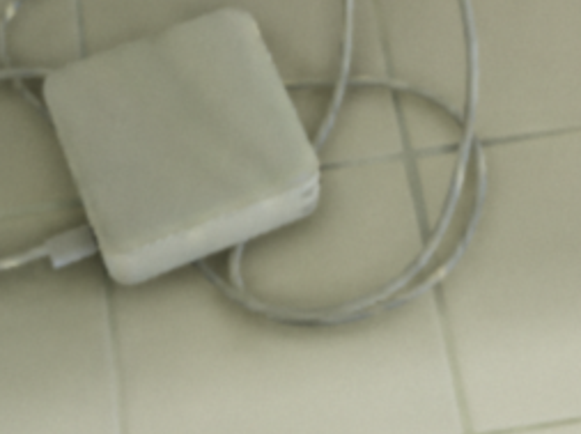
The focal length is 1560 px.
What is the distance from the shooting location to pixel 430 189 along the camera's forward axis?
0.55 meters

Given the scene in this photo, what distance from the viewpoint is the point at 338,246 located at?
21.41 inches

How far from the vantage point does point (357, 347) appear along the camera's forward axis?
1.721 feet

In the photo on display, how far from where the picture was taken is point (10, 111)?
0.58 m

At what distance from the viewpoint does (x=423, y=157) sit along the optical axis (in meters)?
0.56

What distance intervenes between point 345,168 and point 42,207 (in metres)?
0.11

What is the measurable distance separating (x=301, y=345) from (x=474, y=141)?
9.9 cm

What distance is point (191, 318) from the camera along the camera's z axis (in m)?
0.53

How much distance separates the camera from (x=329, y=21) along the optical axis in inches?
23.28

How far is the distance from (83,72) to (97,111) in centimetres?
1.7

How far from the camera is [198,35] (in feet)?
1.81

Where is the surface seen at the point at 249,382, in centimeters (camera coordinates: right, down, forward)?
(-1.4, 5.5, 52.0)

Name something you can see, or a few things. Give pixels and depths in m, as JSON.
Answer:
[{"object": "charger cable", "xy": [320, 315], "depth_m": 0.509}, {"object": "white power adapter", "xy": [168, 168], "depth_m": 0.524}]

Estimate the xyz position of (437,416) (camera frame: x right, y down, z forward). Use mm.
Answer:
(48, 66, 511)

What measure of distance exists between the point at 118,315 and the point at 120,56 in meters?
0.09
